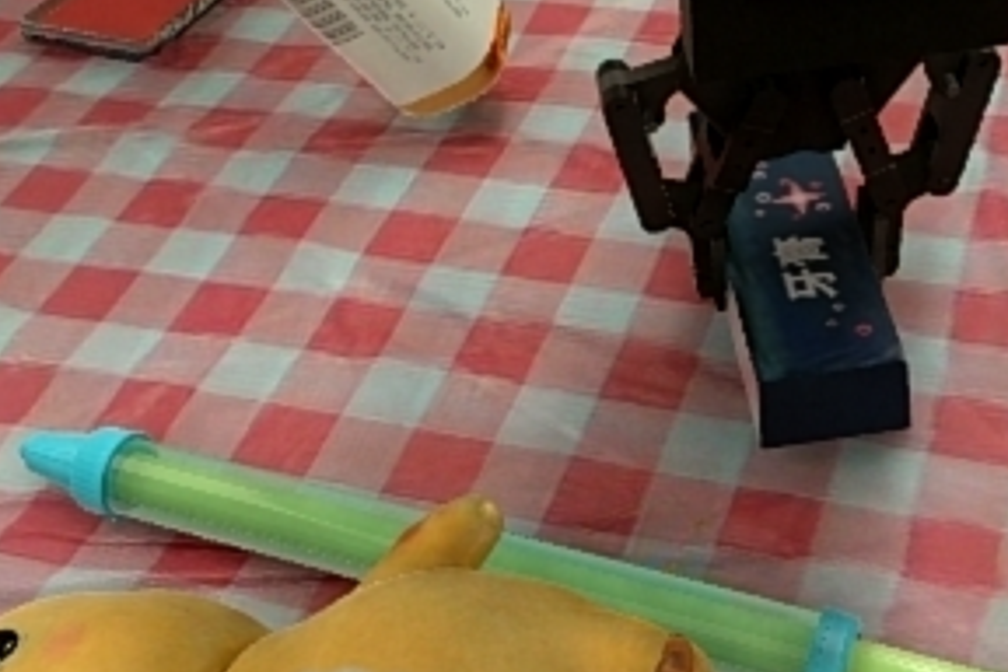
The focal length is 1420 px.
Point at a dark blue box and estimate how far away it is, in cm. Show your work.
Pixel: (817, 246)
Edge pixels: (728, 321), (881, 283)
Apparent span = sqrt((881 - 728)**2 + (321 - 283)**2) = 158 px
Actual span ~ 5.6 cm
Depth = focal length * actual span / apparent span = 1420 * 5.6 / 158 = 50.3 cm
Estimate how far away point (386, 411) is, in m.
0.533
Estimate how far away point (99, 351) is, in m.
0.566
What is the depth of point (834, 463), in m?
0.499
